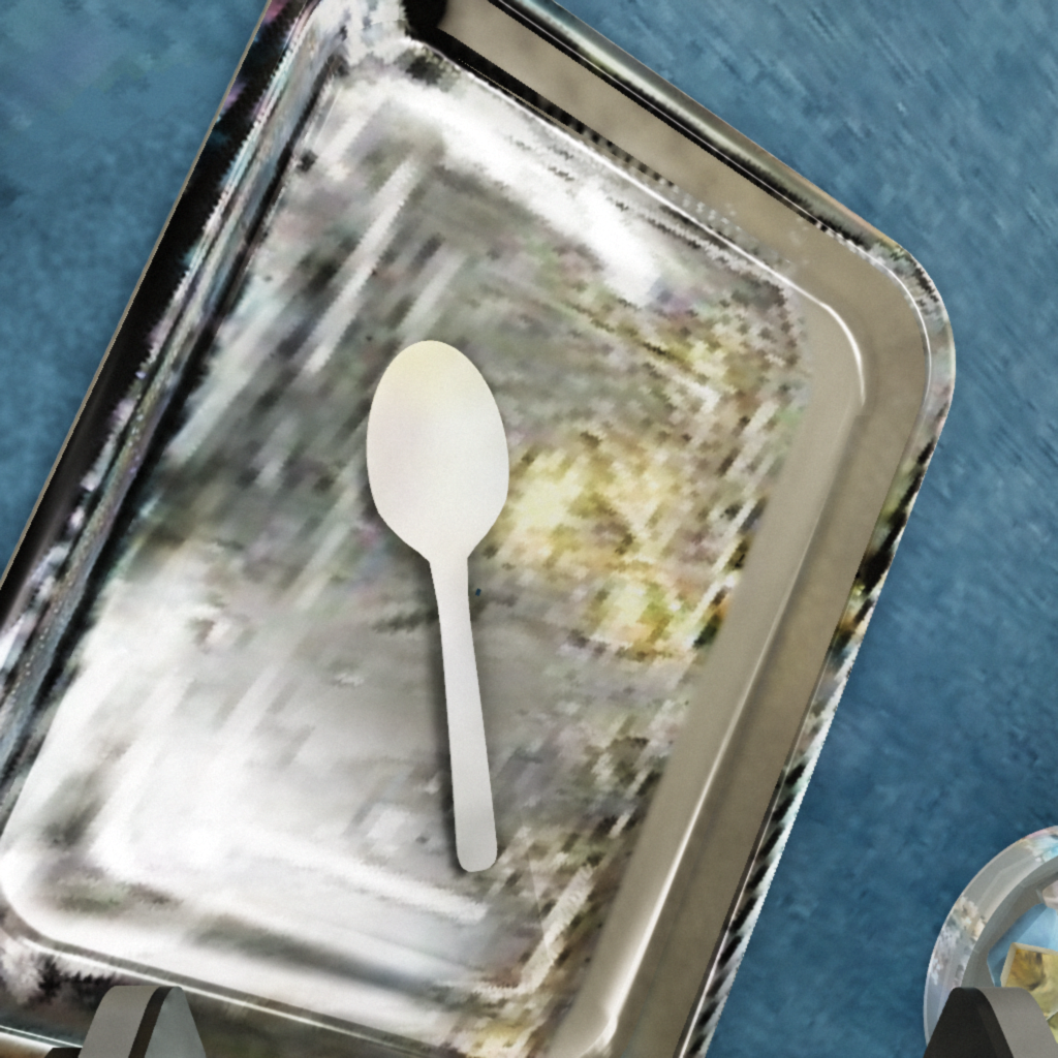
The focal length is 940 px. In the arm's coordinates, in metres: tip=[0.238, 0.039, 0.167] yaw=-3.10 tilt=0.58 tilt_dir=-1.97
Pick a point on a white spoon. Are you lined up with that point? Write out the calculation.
White spoon: at (424, 454)
Where the gripper would land: (413, 721)
Error right in the image ≈ 0.003 m
Error up in the image ≈ 0.065 m
Image right, in the arm's axes = (cos(yaw), sin(yaw)) = (cos(-3.10), sin(-3.10)) = (-0.999, -0.042)
Image up, in the arm's axes = (-sin(yaw), cos(yaw)) = (0.042, -0.999)
Move = error right · image right + error up · image up = 0.003 · (-0.999, -0.042) + 0.065 · (0.042, -0.999) = (0.000, -0.065) m
New position = tip + move = (0.238, 0.039) + (0.000, -0.065) = (0.238, -0.026) m
Distance to move = √(0.000² + (-0.065)²) = 0.065 m
Lined up (within 0.02 m)? 0.065 ≥ 0.02, so no
